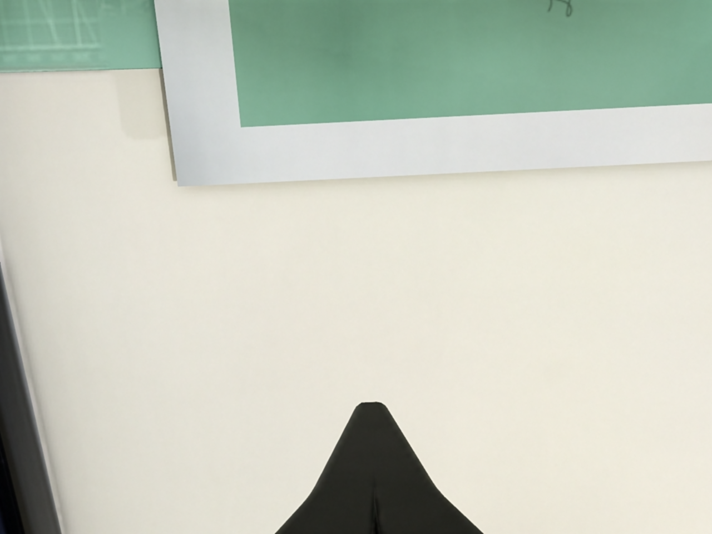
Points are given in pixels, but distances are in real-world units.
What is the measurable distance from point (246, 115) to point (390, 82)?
6.2 centimetres

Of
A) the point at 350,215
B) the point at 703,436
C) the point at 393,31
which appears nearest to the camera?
the point at 393,31

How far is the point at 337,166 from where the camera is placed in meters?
0.293

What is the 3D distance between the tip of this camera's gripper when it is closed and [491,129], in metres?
0.199

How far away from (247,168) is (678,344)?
21.5 cm

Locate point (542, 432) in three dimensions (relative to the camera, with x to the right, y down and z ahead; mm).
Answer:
(91, 81, 335)

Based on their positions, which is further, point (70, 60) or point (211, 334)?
point (211, 334)

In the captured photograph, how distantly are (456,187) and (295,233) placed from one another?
0.075m

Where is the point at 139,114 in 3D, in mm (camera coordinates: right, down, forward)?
(-93, -65, 292)

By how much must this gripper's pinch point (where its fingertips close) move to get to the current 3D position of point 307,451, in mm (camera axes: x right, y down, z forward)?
(-27, 64, 222)

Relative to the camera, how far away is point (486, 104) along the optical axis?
28.5cm

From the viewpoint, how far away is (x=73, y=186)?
302 mm

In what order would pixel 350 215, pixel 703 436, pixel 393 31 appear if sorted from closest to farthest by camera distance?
pixel 393 31 → pixel 350 215 → pixel 703 436

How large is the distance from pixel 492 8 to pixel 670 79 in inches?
3.14

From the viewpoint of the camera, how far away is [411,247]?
30.8cm

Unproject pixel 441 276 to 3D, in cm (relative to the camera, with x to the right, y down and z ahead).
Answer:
(3.9, 0.4, 31.2)

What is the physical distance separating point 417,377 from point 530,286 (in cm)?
6.9

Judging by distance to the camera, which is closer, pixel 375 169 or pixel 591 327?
pixel 375 169

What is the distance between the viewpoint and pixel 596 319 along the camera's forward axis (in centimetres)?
31.8

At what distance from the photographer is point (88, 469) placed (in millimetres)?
343

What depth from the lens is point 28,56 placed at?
0.931 ft

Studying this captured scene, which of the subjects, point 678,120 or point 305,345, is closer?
point 678,120

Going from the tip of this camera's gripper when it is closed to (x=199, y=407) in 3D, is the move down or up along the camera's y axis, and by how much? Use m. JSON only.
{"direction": "down", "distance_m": 0.040}

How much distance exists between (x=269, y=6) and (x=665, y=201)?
0.189 m

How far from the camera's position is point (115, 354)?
32.5cm

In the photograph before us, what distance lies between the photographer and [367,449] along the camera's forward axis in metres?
0.093

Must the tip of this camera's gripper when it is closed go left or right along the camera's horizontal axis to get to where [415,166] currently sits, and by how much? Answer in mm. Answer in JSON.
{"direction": "right", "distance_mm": 23}
